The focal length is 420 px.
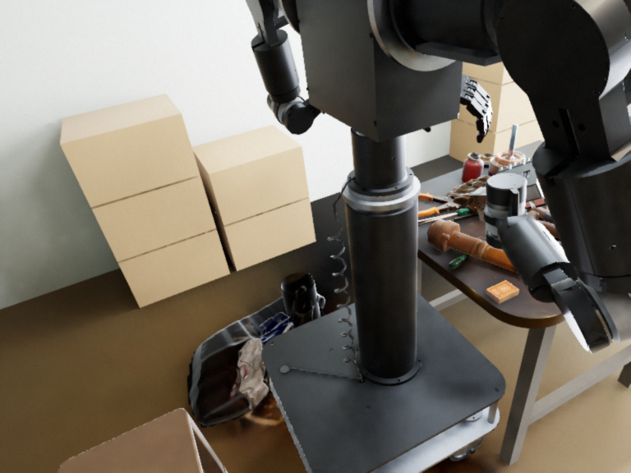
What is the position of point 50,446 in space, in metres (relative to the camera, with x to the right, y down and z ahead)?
(-1.020, 0.808, 1.631)

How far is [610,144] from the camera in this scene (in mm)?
400

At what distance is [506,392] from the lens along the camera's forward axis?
158.4 cm

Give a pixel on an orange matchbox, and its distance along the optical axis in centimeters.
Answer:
(496, 291), 96.4 centimeters

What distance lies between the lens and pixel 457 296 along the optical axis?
1721 millimetres

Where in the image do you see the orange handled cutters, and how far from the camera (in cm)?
(447,202), 131.2 cm

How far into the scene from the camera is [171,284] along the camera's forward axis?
2254 millimetres

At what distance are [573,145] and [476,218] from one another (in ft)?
2.697

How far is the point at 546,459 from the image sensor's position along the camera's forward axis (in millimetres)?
1375

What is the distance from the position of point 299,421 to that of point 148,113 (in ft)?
4.917

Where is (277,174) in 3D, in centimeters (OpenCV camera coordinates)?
(-20.0, -32.5, 221.9)

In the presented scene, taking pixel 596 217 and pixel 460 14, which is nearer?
pixel 596 217

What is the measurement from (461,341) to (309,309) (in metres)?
0.681

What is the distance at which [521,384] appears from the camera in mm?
1168

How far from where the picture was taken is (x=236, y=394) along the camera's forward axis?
1648 millimetres

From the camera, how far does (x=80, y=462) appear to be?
0.983 meters

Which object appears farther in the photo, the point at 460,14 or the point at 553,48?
the point at 460,14

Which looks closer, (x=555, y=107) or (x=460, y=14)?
(x=555, y=107)

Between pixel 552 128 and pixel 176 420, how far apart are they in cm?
101.4
